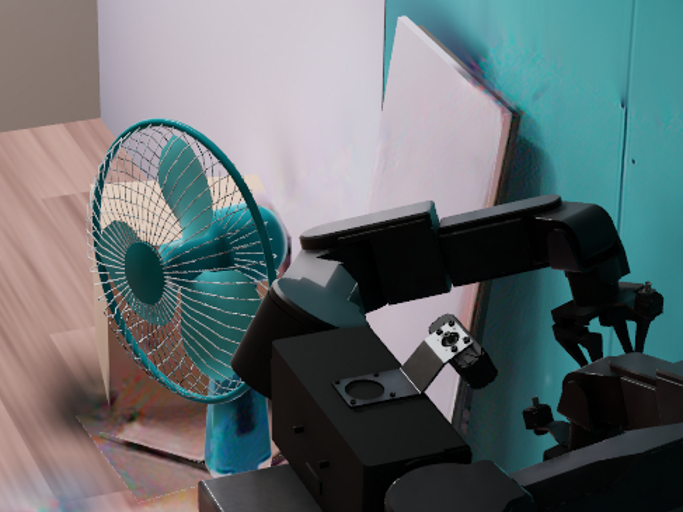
I need the actual distance from point x=448, y=455 to point x=125, y=328, not the on-screen one.
1.04 m
Estimate depth: point x=180, y=185.
3.34 m
Depth check: is point x=125, y=328 in front of point x=448, y=455 from the camera's point of view? (Y/N)
N
